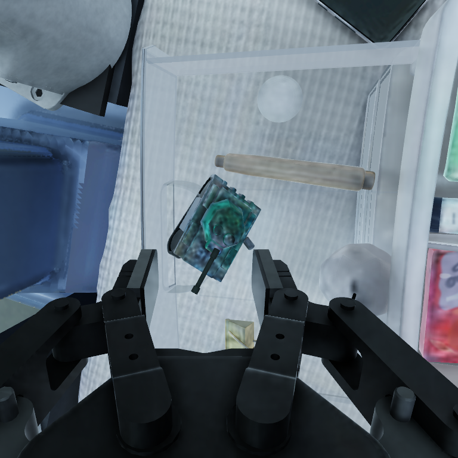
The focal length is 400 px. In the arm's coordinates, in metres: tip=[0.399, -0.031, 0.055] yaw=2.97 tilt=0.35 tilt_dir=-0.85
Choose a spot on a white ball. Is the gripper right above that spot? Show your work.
White ball: pixel (278, 102)
Where the gripper would land: (227, 250)
Offset right in the image ≈ 0.025 m
Offset up in the image ≈ 0.079 m
Image right, in the arm's axes = (cos(yaw), sin(yaw)) = (cos(2.97), sin(2.97)) = (-0.985, 0.171)
Image up, in the arm's axes = (-sin(yaw), cos(yaw)) = (-0.171, -0.985)
Move = offset right * image right + offset up * image up = 0.025 * (-0.985, 0.171) + 0.079 * (-0.171, -0.985) = (-0.038, -0.074) m
Target = tip + move = (0.399, -0.031) + (-0.038, -0.074) = (0.361, -0.105) m
Length of the move = sqrt((-0.038)^2 + (-0.074)^2) = 0.083 m
Lined up (within 0.02 m)? 0.083 >= 0.02, so no
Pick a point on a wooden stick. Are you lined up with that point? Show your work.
Wooden stick: pixel (321, 173)
Where the gripper would land: (227, 250)
Offset right in the image ≈ 0.048 m
Offset up in the image ≈ 0.043 m
Image right, in the arm's axes = (cos(yaw), sin(yaw)) = (cos(2.97), sin(2.97)) = (-0.985, 0.171)
Image up, in the arm's axes = (-sin(yaw), cos(yaw)) = (-0.171, -0.985)
Move = offset right * image right + offset up * image up = 0.048 * (-0.985, 0.171) + 0.043 * (-0.171, -0.985) = (-0.055, -0.034) m
Target = tip + move = (0.399, -0.031) + (-0.055, -0.034) = (0.344, -0.065) m
Length of the move = sqrt((-0.055)^2 + (-0.034)^2) = 0.065 m
Lined up (within 0.02 m)? 0.065 >= 0.02, so no
